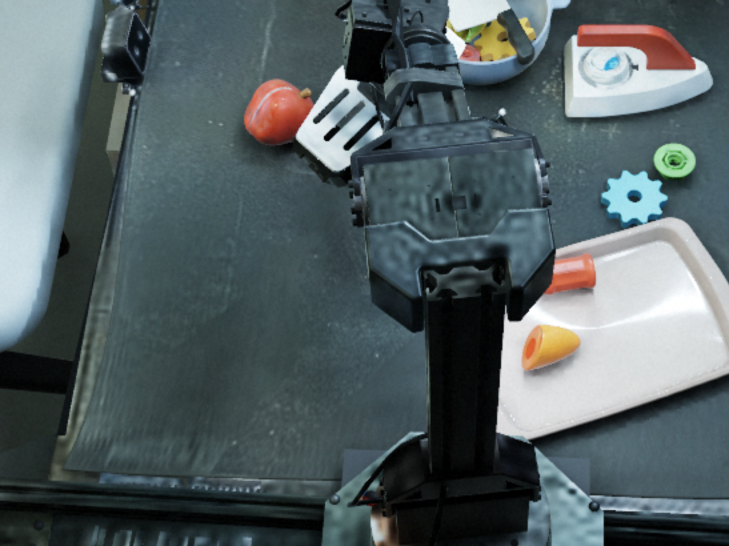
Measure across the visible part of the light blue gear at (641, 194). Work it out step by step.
Physical span ~ 4.7 cm
Endpoints: (607, 205), (661, 189)
Apparent span = sqrt((661 - 607)**2 + (205 - 189)**2) = 56 px
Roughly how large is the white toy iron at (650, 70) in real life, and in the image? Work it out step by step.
Physical span ~ 12.1 cm
Endpoints: (565, 72), (707, 69)
Apparent span = sqrt((707 - 565)**2 + (72 - 69)**2) = 142 px
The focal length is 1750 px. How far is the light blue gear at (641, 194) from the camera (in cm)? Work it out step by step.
Depth = focal length * physical span / apparent span = 1750 * 4.7 / 56 = 146.9 cm
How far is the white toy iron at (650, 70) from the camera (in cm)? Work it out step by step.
Depth = focal length * physical span / apparent span = 1750 * 12.1 / 142 = 149.1 cm
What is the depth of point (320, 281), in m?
1.428
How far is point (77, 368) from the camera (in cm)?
139.4
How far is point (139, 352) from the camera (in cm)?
139.9
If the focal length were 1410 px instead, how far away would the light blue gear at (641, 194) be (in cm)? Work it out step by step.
Depth = focal length * physical span / apparent span = 1410 * 4.7 / 56 = 118.3 cm
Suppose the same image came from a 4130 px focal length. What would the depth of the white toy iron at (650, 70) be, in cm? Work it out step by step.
Depth = focal length * physical span / apparent span = 4130 * 12.1 / 142 = 351.9 cm
